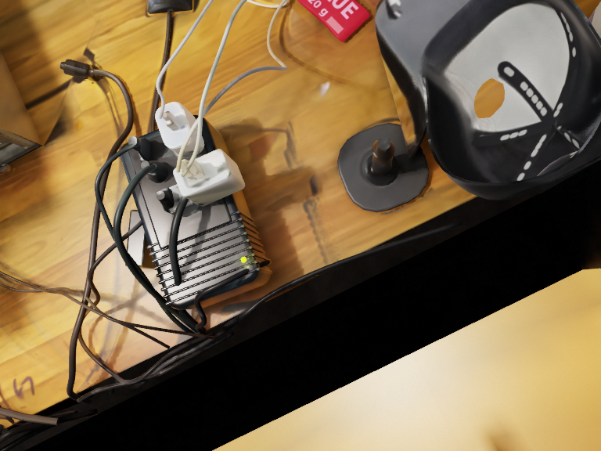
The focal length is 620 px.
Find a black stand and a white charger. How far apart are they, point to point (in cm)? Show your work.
Black stand: pixel (370, 176), depth ≈ 63.0 cm
White charger: pixel (206, 186), depth ≈ 53.8 cm
Offset in the image plane ≈ 15.4 cm
Depth offset = 63.0 − 53.8 = 9.2 cm
Distance = √(offset in the image plane² + depth offset²) = √(15.4² + 9.2²) = 17.9 cm
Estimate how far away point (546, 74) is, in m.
0.60
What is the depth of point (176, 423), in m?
0.90
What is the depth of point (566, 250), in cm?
85.6
